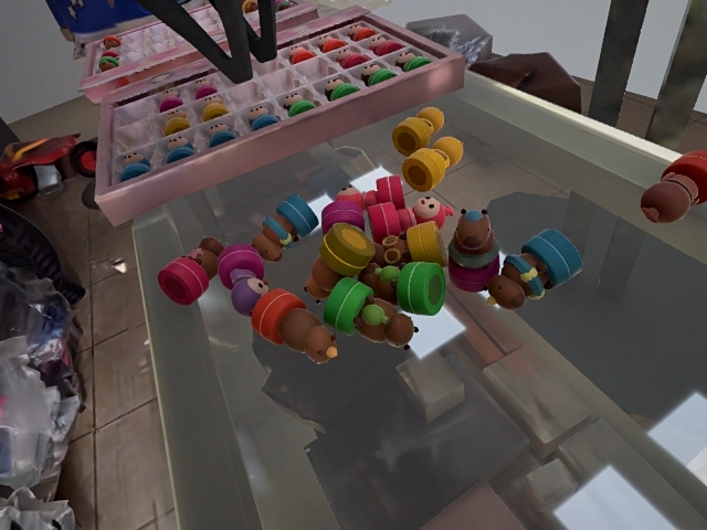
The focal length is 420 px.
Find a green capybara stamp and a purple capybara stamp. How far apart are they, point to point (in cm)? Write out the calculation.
Green capybara stamp: pixel (398, 329), depth ≈ 16.2 cm
Purple capybara stamp: pixel (471, 261), depth ≈ 17.4 cm
Gap across the image ≈ 4.1 cm
Depth gap = 17.4 - 16.2 = 1.2 cm
Total distance = √(gap across the image² + depth gap²) = √(4.1² + 1.2²) = 4.3 cm
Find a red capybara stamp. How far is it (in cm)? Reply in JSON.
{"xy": [203, 267], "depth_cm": 21.6}
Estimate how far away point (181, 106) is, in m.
0.364
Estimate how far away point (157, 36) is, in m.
0.565
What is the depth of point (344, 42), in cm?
40.0
